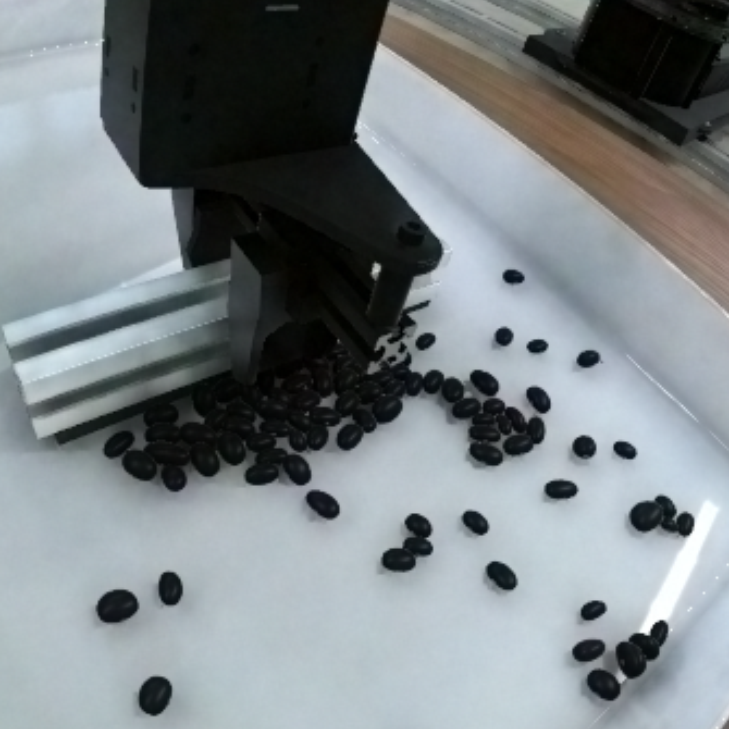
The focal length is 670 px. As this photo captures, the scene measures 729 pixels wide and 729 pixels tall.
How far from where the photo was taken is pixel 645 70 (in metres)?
0.370

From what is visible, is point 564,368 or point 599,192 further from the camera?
point 599,192

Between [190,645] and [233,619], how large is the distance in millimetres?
11

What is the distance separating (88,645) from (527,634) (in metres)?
0.096

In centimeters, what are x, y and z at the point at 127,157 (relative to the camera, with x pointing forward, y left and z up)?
(11.0, 4.3, 3.7)

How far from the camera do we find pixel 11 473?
0.140 meters

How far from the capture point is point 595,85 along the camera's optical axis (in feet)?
1.320

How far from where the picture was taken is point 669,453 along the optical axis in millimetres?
189

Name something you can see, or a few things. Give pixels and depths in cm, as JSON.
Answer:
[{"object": "silver aluminium profile bar", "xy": [77, 351], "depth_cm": 13.6}]

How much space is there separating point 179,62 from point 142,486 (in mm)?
94

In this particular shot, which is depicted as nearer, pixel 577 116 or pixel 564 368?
pixel 564 368

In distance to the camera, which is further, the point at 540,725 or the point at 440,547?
the point at 440,547

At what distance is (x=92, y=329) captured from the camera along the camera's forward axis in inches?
5.81

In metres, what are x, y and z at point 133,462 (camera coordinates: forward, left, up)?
(0.145, 0.053, -0.022)

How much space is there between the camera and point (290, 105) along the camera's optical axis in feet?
0.371

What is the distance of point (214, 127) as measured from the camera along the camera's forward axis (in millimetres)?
107

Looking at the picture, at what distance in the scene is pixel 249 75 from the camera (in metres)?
0.103

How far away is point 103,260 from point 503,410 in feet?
0.419
